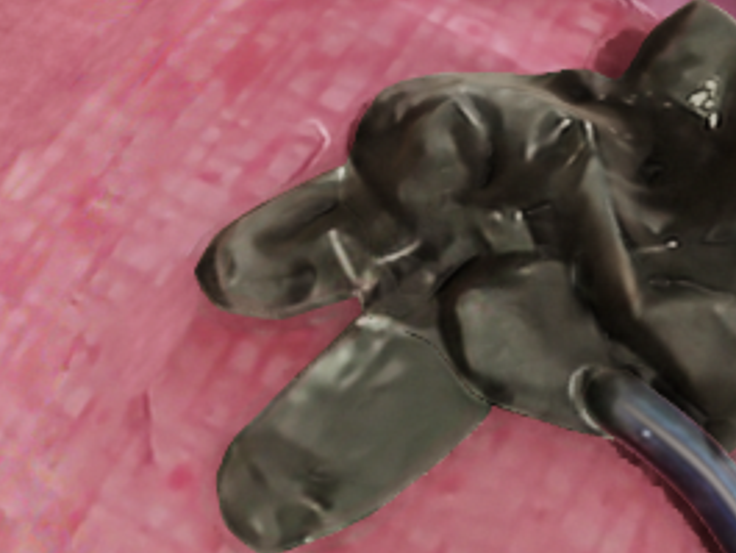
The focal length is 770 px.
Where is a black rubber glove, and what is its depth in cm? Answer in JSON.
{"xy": [709, 262], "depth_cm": 13.5}
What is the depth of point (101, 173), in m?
0.176
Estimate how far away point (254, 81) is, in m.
0.185
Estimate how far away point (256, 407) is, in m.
0.156
